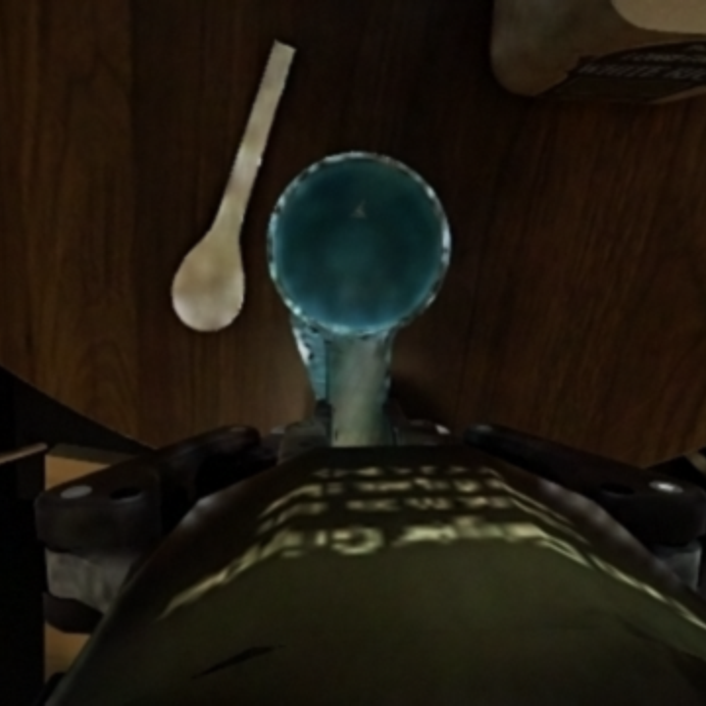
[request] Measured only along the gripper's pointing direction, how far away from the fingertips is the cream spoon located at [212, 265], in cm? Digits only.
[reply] 8.5
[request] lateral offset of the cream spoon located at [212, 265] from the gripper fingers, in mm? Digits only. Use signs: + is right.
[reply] -75
